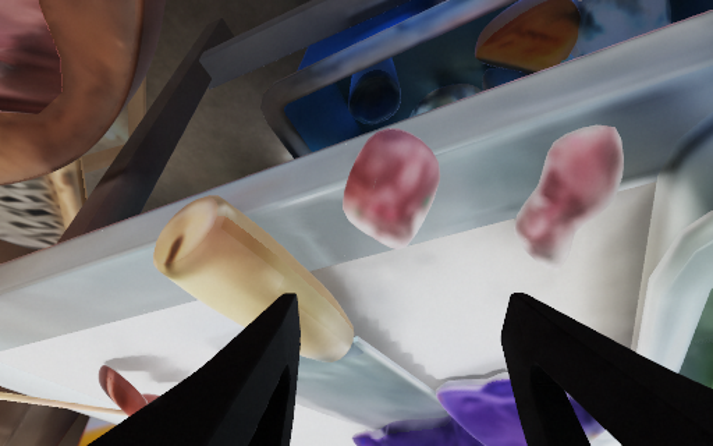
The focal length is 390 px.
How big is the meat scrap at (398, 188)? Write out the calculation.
Physical size ≈ 2.9 cm
Edges: (352, 166), (431, 205)
Apparent size = √((431 - 352)² + (205 - 166)²) = 88 px
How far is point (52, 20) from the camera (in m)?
0.232
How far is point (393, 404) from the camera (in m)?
0.281
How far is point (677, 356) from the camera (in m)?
0.117
